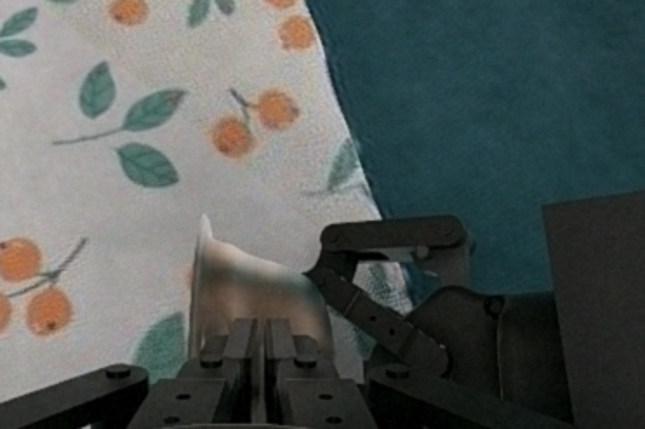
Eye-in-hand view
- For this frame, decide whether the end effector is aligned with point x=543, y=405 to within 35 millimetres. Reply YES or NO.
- NO
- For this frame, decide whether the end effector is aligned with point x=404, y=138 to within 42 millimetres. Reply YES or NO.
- NO
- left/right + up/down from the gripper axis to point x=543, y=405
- The alignment correction needed for point x=543, y=405 in the gripper frame is 83 millimetres to the right and 19 millimetres down.
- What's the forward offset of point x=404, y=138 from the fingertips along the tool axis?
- The along-axis distance from the fingertips to point x=404, y=138 works out to 192 millimetres.
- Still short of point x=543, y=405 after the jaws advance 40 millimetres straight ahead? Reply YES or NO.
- NO
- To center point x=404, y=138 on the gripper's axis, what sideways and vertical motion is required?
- The alignment correction needed for point x=404, y=138 in the gripper's own frame is 76 millimetres to the right and 61 millimetres up.
